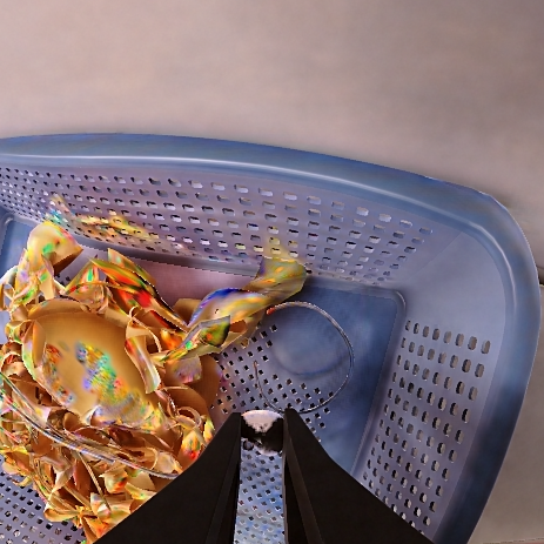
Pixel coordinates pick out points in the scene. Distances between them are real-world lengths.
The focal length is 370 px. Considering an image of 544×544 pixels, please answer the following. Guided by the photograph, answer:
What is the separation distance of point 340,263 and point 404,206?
1.79 inches

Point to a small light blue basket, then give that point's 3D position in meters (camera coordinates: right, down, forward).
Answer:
(488, 261), at (0.061, -0.004, 0.092)

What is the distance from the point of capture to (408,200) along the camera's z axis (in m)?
0.092

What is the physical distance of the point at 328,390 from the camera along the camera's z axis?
0.482 ft

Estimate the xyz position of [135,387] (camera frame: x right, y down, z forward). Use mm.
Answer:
(-46, 38, 115)

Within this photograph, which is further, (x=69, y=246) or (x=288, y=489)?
(x=69, y=246)

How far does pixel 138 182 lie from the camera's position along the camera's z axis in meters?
0.111

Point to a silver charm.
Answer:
(263, 432)

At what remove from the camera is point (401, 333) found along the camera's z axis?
0.145 meters

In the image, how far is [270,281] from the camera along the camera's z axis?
0.144 m

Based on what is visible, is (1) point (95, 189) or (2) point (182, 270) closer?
(1) point (95, 189)

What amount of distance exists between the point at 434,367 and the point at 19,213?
0.211 m

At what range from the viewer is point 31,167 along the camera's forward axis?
111 millimetres

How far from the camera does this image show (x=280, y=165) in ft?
0.315

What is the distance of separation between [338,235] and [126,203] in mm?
74

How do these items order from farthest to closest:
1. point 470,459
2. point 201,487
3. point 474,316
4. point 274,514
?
point 274,514, point 474,316, point 470,459, point 201,487

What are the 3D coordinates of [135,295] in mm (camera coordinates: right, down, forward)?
(-50, 8, 129)

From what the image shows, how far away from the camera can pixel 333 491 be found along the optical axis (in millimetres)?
58

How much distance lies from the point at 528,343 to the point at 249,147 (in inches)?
3.63
